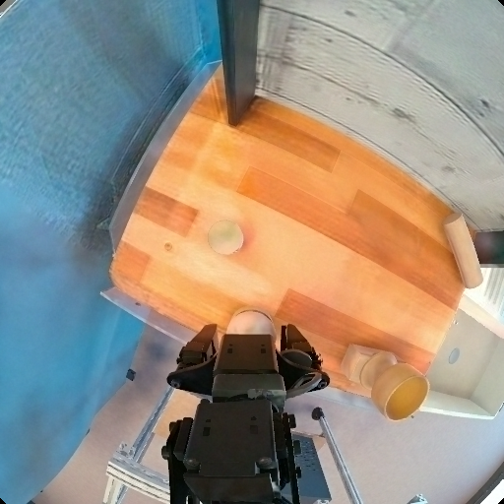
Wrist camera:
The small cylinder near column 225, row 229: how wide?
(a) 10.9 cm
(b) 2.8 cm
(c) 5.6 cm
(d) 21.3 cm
(b) 2.8 cm
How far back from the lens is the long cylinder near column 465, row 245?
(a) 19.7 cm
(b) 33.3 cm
(a) 19.7 cm
